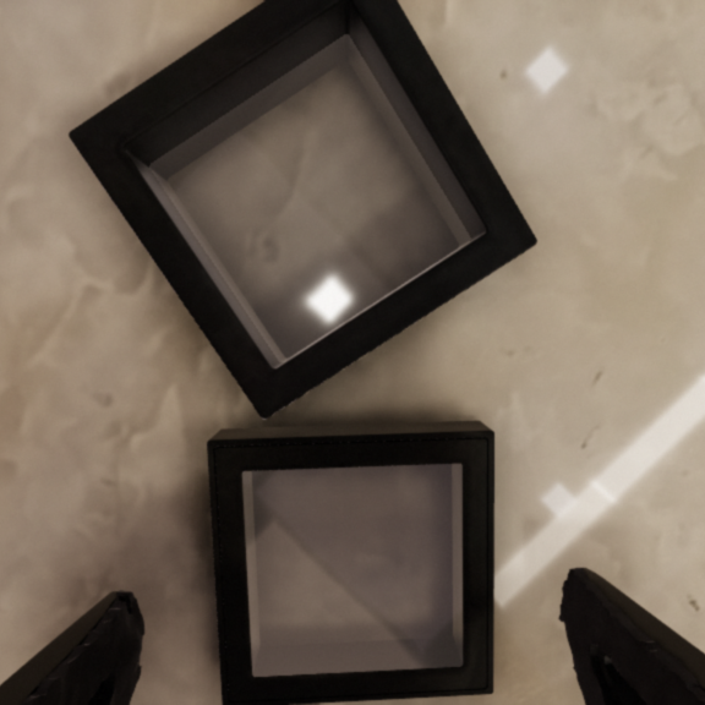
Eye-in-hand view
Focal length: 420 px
Input: Hey, is the hand aimed at point [223, 633] to within about 16 mm?
Output: No.
Input: offset fingertips→point [668, 208], gripper frame, all three axes
(Unit: millimeters) Tell me briefly.
Output: 84 mm right, 77 mm up and 52 mm forward, gripper frame.
Input: How far does point [223, 633] lie from the point of view of this shot (millimeters)? Tell me briefly.
Output: Close to 106 mm.
